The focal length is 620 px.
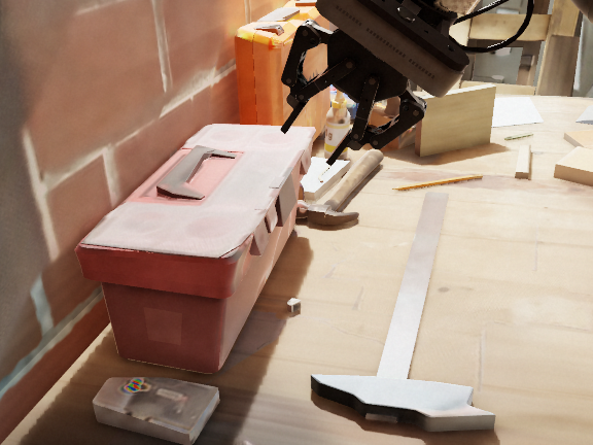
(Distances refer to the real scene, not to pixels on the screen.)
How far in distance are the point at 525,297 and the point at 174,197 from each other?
1.441 feet

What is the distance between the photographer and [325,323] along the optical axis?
0.734 m

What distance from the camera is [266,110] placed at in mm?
998

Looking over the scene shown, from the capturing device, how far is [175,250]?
604 millimetres

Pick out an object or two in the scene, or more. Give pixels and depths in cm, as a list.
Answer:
- red toolbox [195, 295]: 62.4 cm
- white sheets [516, 109]: 135.9 cm
- translucent bit case [161, 409]: 59.2 cm

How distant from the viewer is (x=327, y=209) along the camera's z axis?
939 mm

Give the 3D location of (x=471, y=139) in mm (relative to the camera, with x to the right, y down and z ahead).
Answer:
(327, -156, 1186)

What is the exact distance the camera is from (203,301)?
0.636 m

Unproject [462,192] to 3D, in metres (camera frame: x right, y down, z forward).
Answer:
(0.270, -0.050, 1.027)

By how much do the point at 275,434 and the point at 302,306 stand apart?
0.205m

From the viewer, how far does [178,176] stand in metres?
0.744

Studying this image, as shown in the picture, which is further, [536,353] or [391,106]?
[391,106]

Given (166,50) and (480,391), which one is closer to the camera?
(480,391)

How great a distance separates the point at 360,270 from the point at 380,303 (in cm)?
7.7

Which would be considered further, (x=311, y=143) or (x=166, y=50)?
(x=311, y=143)

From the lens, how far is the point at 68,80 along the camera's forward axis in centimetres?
61.9

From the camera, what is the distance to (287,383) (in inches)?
25.52

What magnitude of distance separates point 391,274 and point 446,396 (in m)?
0.242
